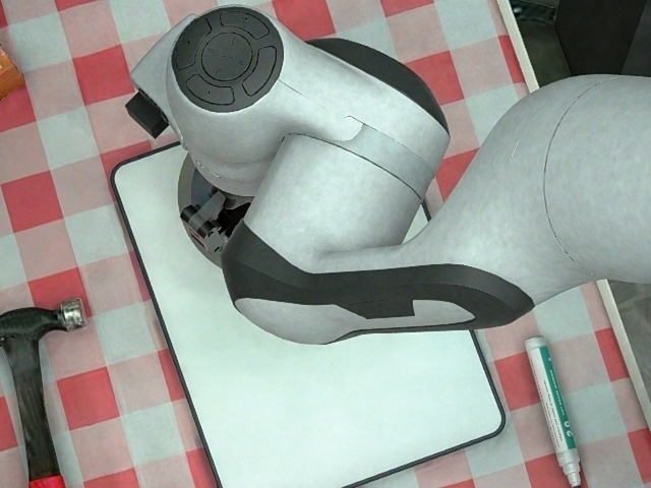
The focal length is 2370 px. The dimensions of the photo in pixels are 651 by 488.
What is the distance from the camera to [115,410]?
72.14 inches

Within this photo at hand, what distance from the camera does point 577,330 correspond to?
6.005 feet

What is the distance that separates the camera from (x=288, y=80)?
4.681 feet

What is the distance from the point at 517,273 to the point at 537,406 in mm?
541

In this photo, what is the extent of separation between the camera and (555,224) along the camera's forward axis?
1.245 meters

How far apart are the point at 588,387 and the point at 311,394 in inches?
8.38

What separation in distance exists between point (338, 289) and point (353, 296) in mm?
11

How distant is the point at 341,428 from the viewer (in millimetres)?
1818

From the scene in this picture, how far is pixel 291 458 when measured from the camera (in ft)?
5.956

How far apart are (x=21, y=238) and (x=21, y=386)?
0.396 feet

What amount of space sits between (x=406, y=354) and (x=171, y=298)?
0.188 meters

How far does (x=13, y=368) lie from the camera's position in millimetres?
1824

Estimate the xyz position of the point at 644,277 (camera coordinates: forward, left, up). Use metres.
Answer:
(1.229, -0.165, -0.017)

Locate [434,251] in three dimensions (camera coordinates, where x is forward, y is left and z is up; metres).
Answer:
(1.316, -0.061, -0.004)

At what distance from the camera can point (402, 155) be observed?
1.451m

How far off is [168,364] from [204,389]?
1.42 inches

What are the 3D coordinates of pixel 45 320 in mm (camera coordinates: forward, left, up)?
(1825, 216, -59)

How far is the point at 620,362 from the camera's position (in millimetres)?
1828
